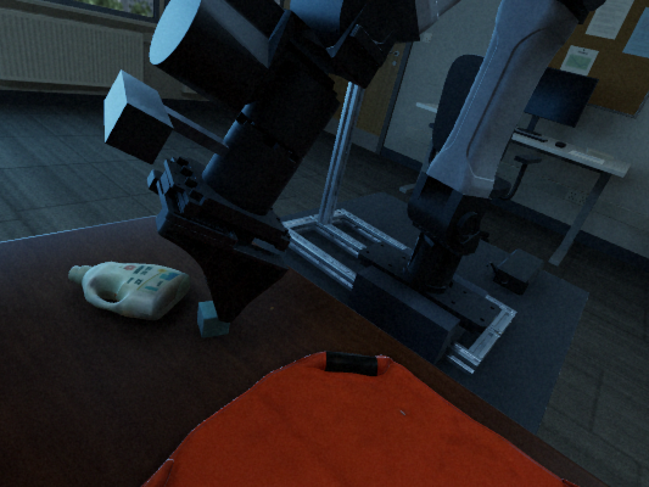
I'd like to know how much farther the point at (275,350) is than the point at (278,444) from where the camera is. -> 84 millimetres behind.
What is the true 3D distance from the point at (275,350) to the white detergent bottle seen at (140,291)? -> Somewhere around 127 millimetres.
Where along the depth axis is the white detergent bottle seen at (140,291), counting from the camera? -> It's about 343 millimetres away.
Give me the difference in range between the point at (620,458) and the point at (395,290), the first being farther. -> Just about 779 millimetres.
How far into the scene is the point at (168,130), counting from the camera? -> It's about 222 millimetres away.
depth of the point at (393,283) -> About 511 millimetres from the camera.
distance camera the point at (242,477) -> Roughly 249 millimetres from the viewpoint.
